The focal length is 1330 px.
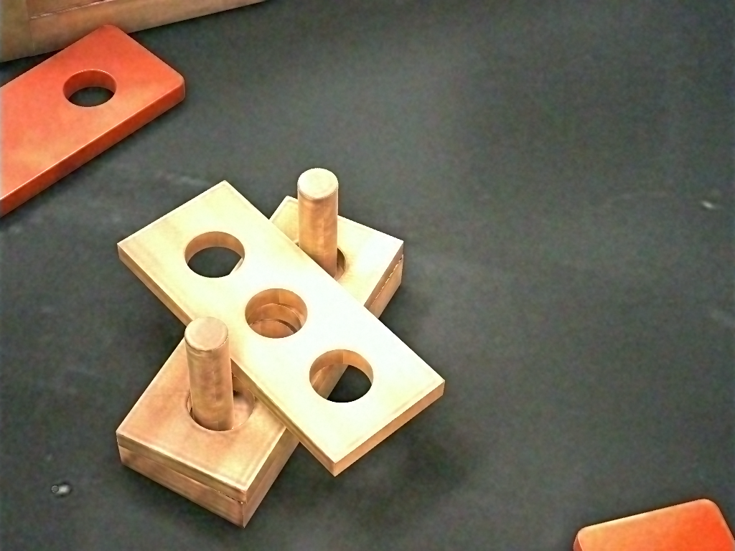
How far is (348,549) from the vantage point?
259 millimetres

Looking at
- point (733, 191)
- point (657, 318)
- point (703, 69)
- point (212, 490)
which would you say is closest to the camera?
point (212, 490)

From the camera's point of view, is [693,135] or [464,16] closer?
[693,135]

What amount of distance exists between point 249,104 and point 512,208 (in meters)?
0.07

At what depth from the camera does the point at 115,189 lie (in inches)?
12.37

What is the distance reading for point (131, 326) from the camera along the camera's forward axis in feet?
0.95

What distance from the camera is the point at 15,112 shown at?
0.32 metres

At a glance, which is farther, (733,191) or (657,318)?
(733,191)

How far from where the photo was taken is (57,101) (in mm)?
322

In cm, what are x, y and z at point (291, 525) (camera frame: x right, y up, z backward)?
(-1.5, -4.9, -26.2)

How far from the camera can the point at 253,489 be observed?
0.828 ft

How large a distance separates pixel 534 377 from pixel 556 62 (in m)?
0.10

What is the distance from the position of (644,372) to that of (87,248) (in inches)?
5.01

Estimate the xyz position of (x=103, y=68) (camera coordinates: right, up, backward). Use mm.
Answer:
(-65, 51, -330)

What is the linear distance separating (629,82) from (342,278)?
109mm

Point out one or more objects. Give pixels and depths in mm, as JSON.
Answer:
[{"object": "thin wooden strip", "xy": [397, 401], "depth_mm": 256}, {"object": "red-orange strip", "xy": [144, 85], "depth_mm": 327}]

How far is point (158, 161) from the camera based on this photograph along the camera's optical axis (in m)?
0.32

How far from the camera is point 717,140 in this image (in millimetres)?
333
